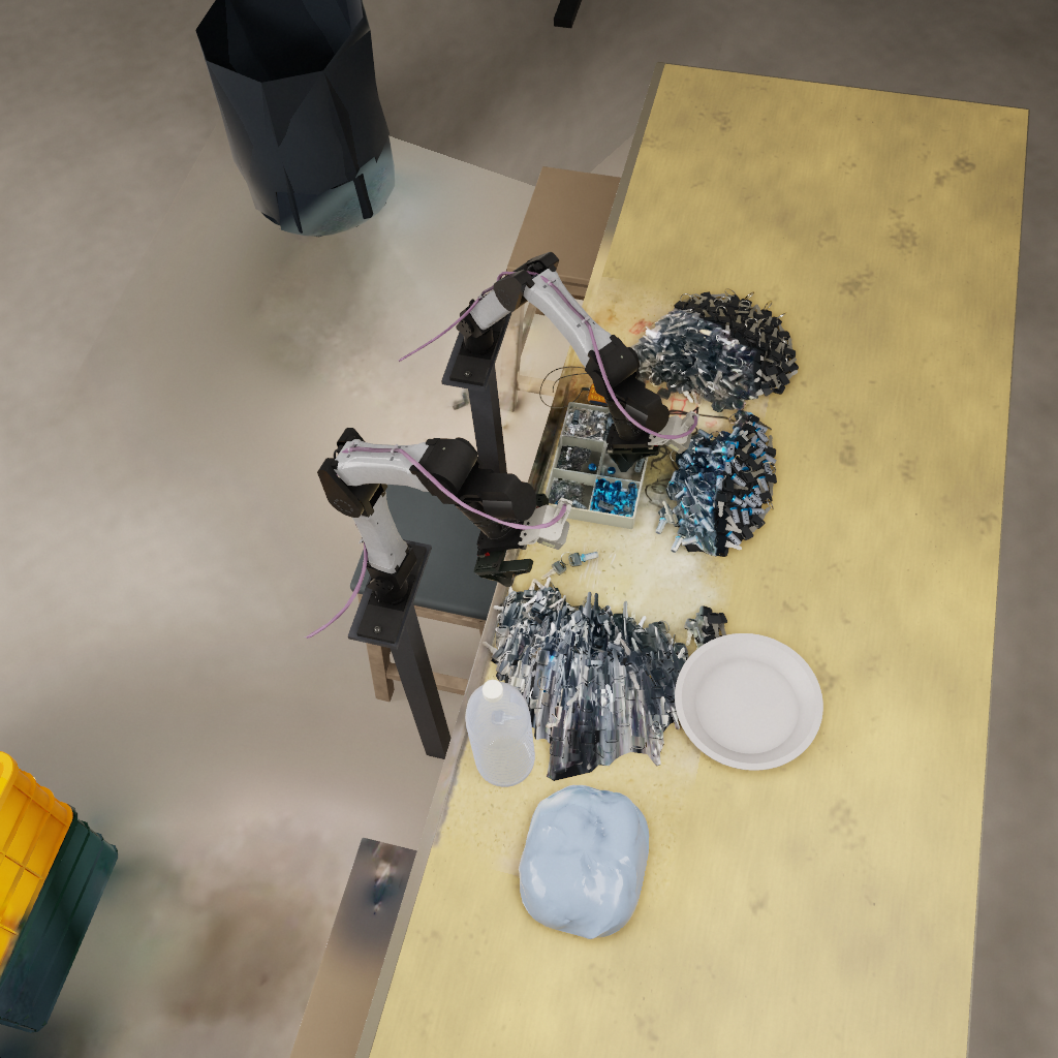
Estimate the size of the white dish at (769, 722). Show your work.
True size ~ 25.9 cm
Edge pixels: (682, 668), (816, 735)
Apparent size = sqrt((816 - 682)**2 + (735 - 668)**2) = 150 px
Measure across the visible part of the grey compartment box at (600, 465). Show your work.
True size ~ 18.6 cm
Edge pixels: (555, 455), (644, 475)
Apparent size = sqrt((644 - 555)**2 + (475 - 455)**2) = 91 px
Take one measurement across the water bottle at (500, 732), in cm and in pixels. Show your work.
True size ~ 10.4 cm
Edge pixels: (470, 740), (531, 725)
Apparent size = sqrt((531 - 470)**2 + (740 - 725)**2) = 63 px
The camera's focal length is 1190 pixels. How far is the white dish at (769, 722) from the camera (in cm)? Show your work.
Depth = focal length * true size / apparent size = 1190 * 25.9 / 150 = 205.5 cm
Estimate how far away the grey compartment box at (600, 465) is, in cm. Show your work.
Depth = focal length * true size / apparent size = 1190 * 18.6 / 91 = 243.2 cm
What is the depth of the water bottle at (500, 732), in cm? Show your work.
Depth = focal length * true size / apparent size = 1190 * 10.4 / 63 = 196.4 cm
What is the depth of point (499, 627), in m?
2.221
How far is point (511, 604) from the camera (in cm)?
222.5
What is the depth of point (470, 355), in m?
2.556
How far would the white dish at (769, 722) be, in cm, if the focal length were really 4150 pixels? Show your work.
Depth = focal length * true size / apparent size = 4150 * 25.9 / 150 = 716.6 cm
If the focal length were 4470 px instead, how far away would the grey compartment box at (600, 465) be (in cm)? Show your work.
Depth = focal length * true size / apparent size = 4470 * 18.6 / 91 = 913.6 cm
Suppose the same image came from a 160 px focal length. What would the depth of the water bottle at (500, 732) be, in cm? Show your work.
Depth = focal length * true size / apparent size = 160 * 10.4 / 63 = 26.4 cm
